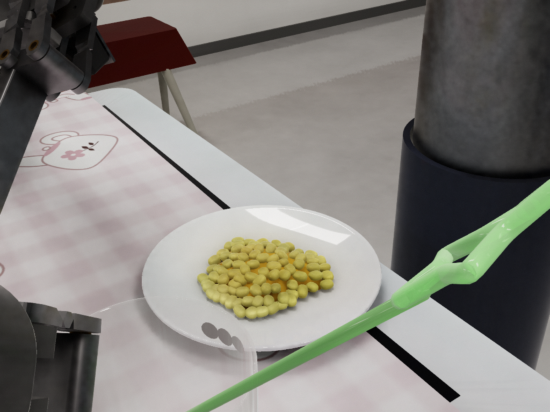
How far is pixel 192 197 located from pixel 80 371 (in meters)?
0.365

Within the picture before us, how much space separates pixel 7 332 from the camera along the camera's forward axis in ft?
0.379

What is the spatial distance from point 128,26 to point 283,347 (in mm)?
1954

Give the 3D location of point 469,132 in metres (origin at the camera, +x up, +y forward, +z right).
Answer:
(0.065, 0.571, 0.172)

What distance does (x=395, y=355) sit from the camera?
376 millimetres

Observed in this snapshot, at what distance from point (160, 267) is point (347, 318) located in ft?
0.432

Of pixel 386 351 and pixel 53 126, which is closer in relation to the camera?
pixel 386 351

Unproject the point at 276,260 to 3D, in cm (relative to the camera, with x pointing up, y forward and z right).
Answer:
(-3.6, 42.6, 0.1)

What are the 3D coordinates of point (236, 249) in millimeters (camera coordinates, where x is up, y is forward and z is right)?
(-30, 444, -27)

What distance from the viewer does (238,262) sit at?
0.424m

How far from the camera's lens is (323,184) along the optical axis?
85.14 inches

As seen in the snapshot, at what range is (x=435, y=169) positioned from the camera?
0.600m

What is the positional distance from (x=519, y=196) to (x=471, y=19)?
16.2 centimetres

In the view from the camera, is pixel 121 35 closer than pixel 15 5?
No

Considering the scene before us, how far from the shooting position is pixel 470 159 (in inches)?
22.92

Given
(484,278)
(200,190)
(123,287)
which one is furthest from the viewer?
(484,278)

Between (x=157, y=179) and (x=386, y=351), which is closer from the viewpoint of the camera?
(x=386, y=351)

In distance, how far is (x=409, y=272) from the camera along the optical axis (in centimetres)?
68.1

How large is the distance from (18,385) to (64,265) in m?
0.353

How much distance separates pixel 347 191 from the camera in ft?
6.955

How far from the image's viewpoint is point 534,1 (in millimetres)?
500

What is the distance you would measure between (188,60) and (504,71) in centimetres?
173.9

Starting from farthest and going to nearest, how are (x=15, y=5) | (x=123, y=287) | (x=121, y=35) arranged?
(x=121, y=35) > (x=123, y=287) > (x=15, y=5)
